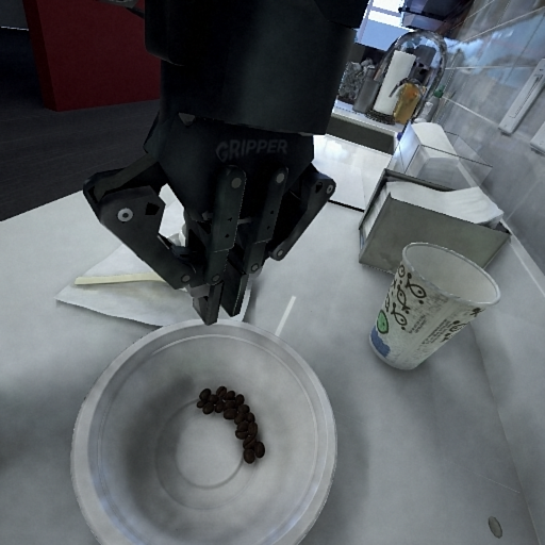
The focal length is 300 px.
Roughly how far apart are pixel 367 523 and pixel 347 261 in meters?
0.326

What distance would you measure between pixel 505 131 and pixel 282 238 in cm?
61.6

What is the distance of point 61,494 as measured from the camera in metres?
0.184

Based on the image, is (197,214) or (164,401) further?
(164,401)

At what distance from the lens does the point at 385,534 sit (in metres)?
0.205

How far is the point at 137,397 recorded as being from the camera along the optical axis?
21.4 cm

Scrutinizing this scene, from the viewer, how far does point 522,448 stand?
266 millimetres

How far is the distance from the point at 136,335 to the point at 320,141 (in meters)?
0.964

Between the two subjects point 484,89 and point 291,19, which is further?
point 484,89

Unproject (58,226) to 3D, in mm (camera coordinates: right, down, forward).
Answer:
(-267, -58, 379)

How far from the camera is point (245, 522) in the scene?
7.43 inches

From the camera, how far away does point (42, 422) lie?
21.2 centimetres

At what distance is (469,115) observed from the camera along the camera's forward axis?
82.8cm

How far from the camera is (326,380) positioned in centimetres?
29.1

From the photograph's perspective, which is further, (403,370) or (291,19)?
(403,370)

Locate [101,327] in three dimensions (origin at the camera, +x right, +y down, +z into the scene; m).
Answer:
(-0.158, 0.051, 0.281)

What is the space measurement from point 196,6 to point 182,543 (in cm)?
24.1
